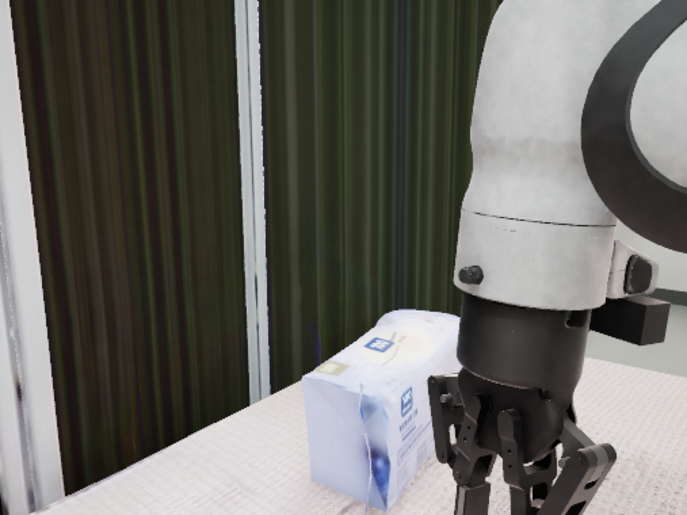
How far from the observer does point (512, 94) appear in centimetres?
34.1

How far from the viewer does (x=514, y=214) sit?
34.5 cm

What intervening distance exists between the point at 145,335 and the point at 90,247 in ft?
0.450

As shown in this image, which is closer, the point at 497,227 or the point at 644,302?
the point at 497,227

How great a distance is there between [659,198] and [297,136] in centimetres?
74.5

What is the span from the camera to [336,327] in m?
1.046

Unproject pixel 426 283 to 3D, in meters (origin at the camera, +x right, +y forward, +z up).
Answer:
(0.145, 1.137, -0.046)

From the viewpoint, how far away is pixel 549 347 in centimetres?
35.7

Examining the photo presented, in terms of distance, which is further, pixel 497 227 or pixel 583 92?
pixel 497 227

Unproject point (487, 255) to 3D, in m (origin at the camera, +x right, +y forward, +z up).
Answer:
(0.079, 0.357, 0.001)

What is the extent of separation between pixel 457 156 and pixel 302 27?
0.361 metres

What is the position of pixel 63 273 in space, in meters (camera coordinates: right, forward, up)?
(-0.247, 0.571, -0.014)

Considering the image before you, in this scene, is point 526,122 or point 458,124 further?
point 458,124

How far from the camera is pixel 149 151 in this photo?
687 mm

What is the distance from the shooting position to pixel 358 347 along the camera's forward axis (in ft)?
2.024

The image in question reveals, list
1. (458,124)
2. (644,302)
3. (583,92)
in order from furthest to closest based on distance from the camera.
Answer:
(458,124) → (644,302) → (583,92)

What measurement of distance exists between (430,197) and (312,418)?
622mm

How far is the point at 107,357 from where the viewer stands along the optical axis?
63.7 cm

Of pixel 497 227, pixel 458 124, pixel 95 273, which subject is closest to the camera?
pixel 497 227

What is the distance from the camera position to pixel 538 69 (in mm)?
332

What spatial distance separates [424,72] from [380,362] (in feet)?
2.045

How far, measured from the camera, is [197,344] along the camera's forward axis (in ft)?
2.655

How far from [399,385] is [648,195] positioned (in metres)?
0.327
